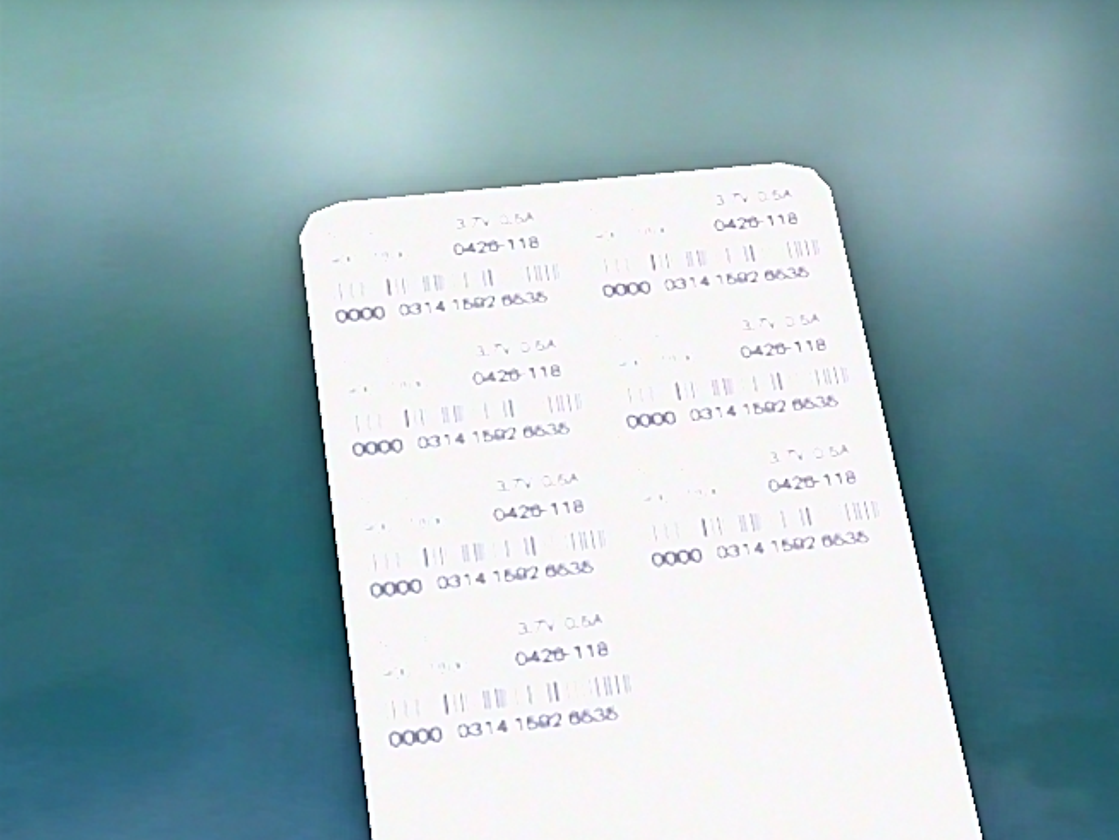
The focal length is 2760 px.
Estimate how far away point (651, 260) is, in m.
0.49
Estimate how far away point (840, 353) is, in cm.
48.4
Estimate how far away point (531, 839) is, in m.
0.43
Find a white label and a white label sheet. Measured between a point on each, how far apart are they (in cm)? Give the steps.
White label: pixel (722, 348), depth ~ 48.3 cm
White label sheet: pixel (789, 820), depth ~ 44.0 cm
Difference in the image plane ~ 7.8 cm
Depth difference = 48.3 - 44.0 = 4.3 cm
Distance = sqrt(difference in the image plane**2 + depth difference**2) = sqrt(7.8**2 + 4.3**2) = 8.9 cm
